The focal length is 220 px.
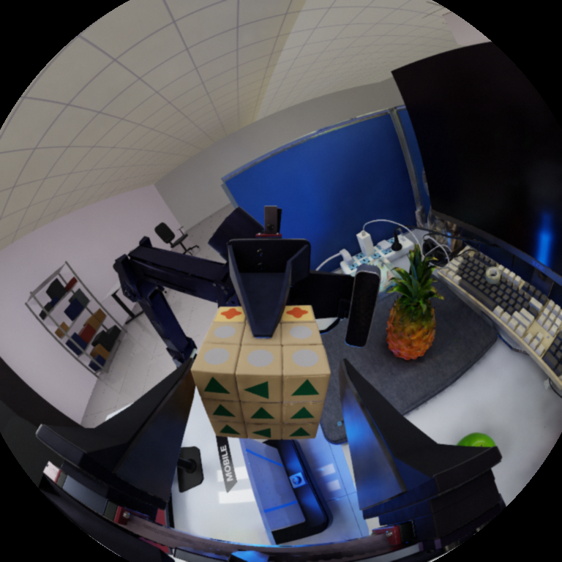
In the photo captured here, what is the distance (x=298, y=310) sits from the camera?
0.416ft

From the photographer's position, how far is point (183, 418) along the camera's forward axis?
8.0 centimetres

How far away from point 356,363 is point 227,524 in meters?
0.455

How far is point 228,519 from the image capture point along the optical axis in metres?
0.246

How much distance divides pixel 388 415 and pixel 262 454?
926 mm

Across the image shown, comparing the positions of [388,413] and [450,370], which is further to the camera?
[450,370]

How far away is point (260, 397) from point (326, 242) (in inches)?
25.59

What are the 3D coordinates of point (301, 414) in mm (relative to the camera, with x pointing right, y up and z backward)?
(10, -63, -91)

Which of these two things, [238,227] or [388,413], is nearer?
[388,413]

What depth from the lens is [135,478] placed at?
0.133 ft

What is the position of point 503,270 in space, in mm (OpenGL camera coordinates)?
(542, 26, -338)

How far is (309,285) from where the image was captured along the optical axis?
20.2 centimetres

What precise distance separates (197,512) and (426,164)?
3.095 ft

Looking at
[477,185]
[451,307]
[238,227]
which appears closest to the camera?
[238,227]

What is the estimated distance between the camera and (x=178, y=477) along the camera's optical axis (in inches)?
13.89

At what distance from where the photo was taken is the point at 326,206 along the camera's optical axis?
2.071ft

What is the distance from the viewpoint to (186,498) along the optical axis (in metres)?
0.302

